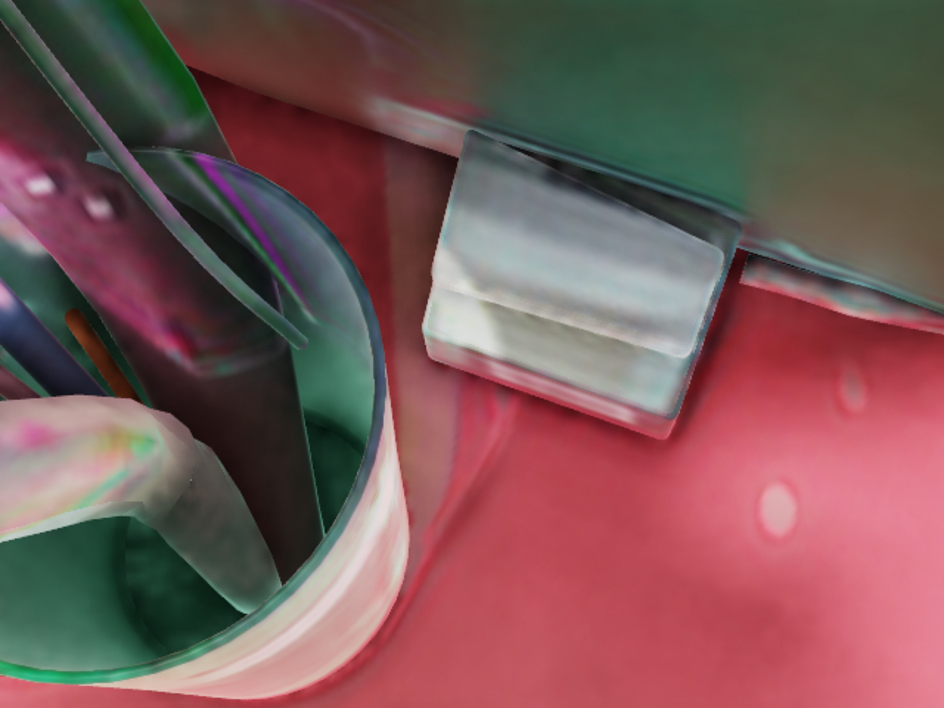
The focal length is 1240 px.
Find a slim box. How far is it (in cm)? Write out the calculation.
Pixel: (542, 230)
Edges: (447, 205), (715, 286)
Apparent size = √((715 - 447)² + (286 - 205)²) = 280 px
Real size ≈ 5.1 cm
Distance = focal length · real size / apparent size = 1240 · 5.1 / 280 = 22.6 cm
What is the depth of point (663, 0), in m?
0.172
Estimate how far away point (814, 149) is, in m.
0.196
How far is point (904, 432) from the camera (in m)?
0.236
